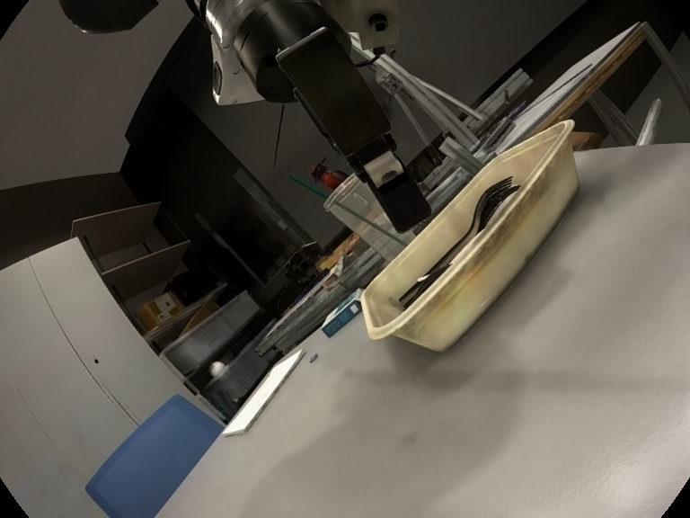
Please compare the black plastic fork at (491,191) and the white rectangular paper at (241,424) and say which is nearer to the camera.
The black plastic fork is closer.

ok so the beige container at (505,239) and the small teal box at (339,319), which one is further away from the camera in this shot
The small teal box is more distant.

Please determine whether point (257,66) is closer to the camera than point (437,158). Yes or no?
yes

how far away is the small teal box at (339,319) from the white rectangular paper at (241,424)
About 25 cm.

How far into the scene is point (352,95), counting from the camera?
11 cm.

